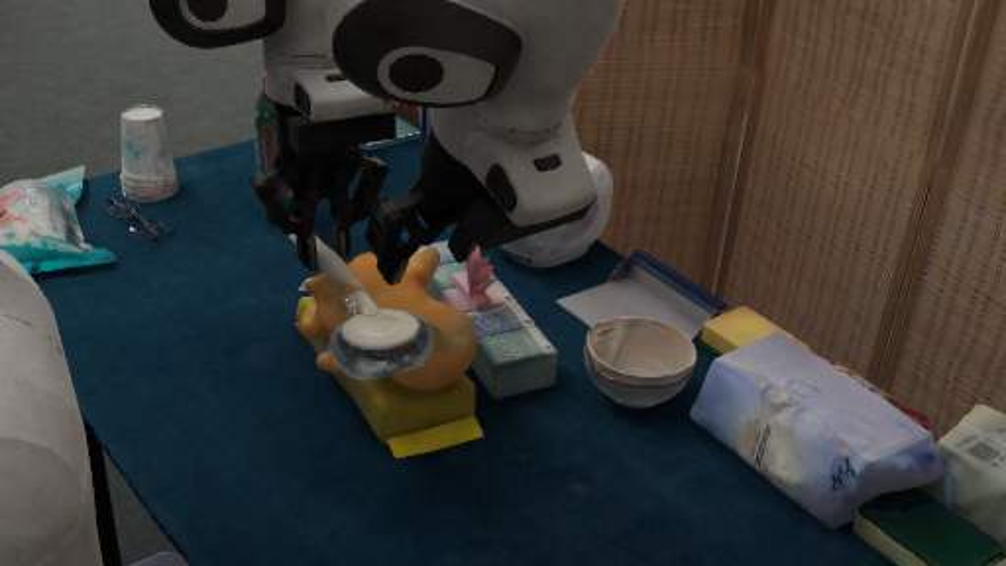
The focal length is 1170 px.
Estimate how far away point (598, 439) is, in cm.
121.6
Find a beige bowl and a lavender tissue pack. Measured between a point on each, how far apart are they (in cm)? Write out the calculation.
Beige bowl: at (669, 358), depth: about 129.1 cm
Lavender tissue pack: at (769, 415), depth: about 115.7 cm
Offset across the image: about 9.3 cm
Depth offset = 129.1 - 115.7 = 13.4 cm
Straight-line distance = sqrt(offset across the image^2 + depth offset^2) = sqrt(9.3^2 + 13.4^2) = 16.3 cm
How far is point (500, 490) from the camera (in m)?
1.141
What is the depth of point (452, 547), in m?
1.071
